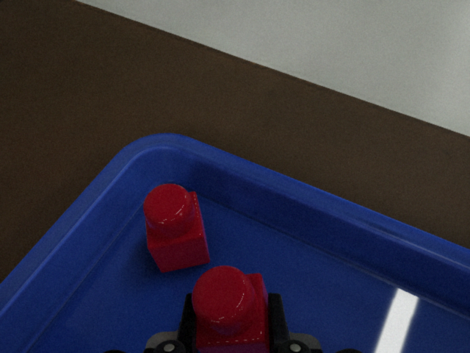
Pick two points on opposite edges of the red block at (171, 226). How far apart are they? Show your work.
Real span ~ 3.3 cm
Opposite edges: (146, 231), (203, 221)
Span in the image = sqrt((203 - 146)**2 + (231 - 221)**2) = 58 px
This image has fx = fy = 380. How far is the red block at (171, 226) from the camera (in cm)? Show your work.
Depth = focal length * real span / span in the image = 380 * 3.3 / 58 = 21.6 cm
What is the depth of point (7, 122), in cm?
32.8
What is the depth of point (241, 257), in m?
0.242
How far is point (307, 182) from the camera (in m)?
0.276
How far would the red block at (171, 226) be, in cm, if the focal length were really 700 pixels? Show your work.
Depth = focal length * real span / span in the image = 700 * 3.3 / 58 = 39.8 cm
